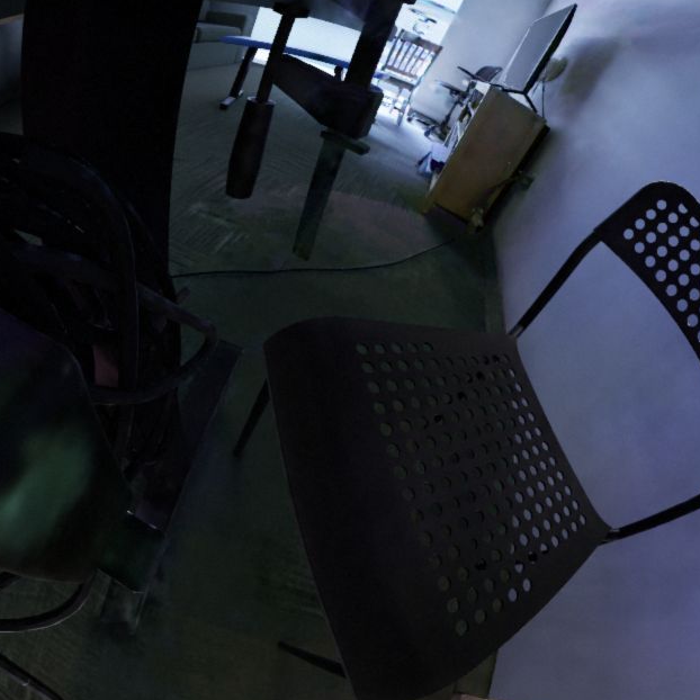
**Question:** Depth reading at the screen at column 530, row 61? Tell me briefly.
**Answer:** Estimated at 116.3cm.

**Question:** From the camera, how far is the black chair at column 368, row 570? Answer in a sentence.
**Answer:** Its depth is about 24.5cm.

**Question:** Tell which is farther away: pixel column 575, row 439 or pixel column 80, row 132. Answer in a sentence.
**Answer:** I think pixel column 575, row 439.

